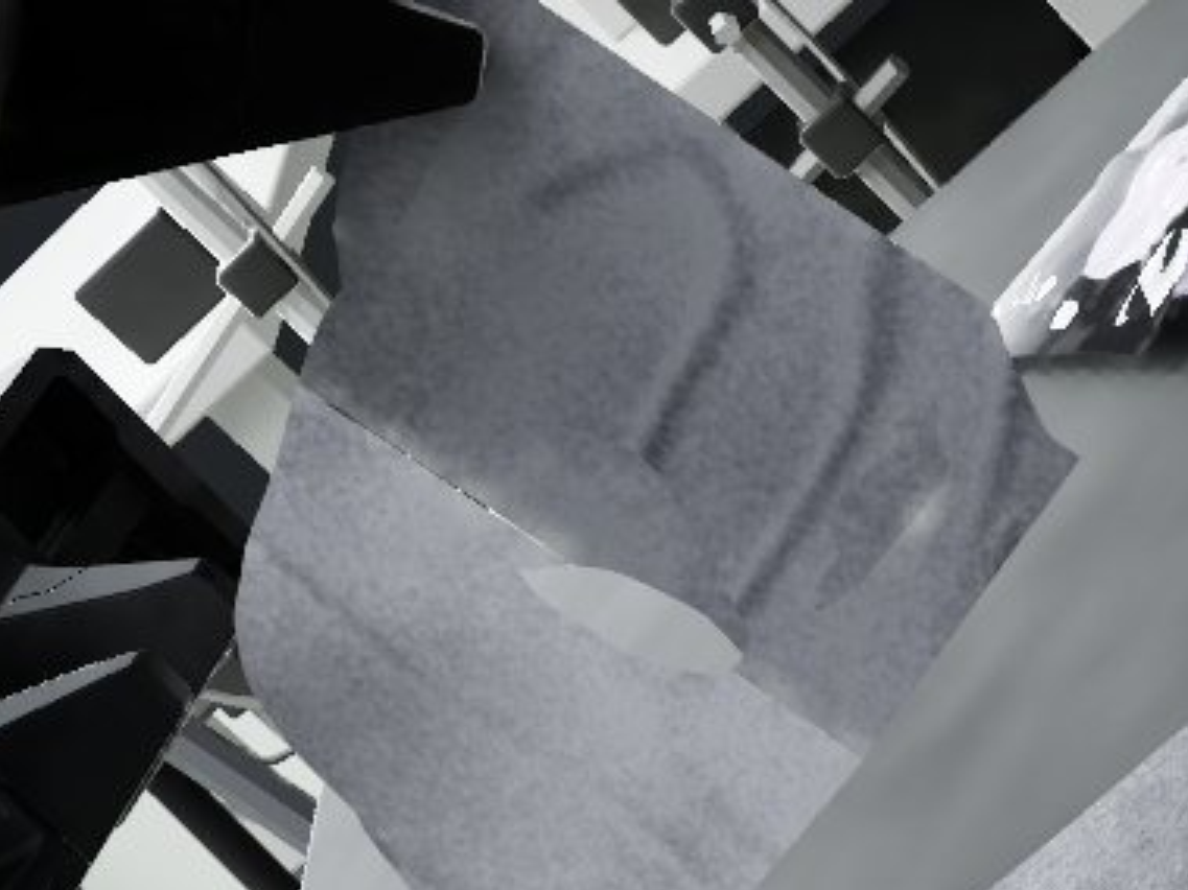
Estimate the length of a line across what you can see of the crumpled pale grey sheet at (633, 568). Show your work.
Physical size ~ 10.4 cm
Opposite edges: (314, 337), (874, 742)
Size in the image = sqrt((874 - 314)**2 + (742 - 337)**2) = 691 px
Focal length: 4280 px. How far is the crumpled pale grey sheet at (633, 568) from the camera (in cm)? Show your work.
Depth = focal length * physical size / size in the image = 4280 * 10.4 / 691 = 64.4 cm
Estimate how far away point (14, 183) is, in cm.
60.8
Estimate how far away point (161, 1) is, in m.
0.609
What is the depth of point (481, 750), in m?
0.669
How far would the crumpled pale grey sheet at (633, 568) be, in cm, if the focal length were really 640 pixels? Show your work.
Depth = focal length * physical size / size in the image = 640 * 10.4 / 691 = 9.6 cm
